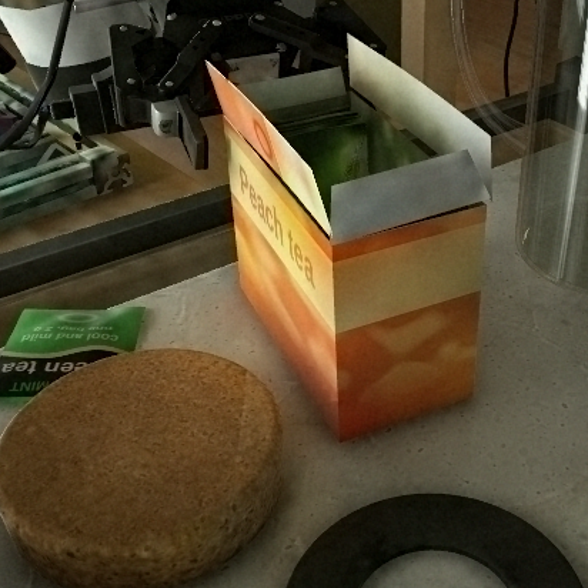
Query: Find the true width of the brown round lid. I need it in mm.
Result: About 112 mm.
Query: how far away is the brown round lid from the camera in this shot
I need it in mm.
Result: About 348 mm.
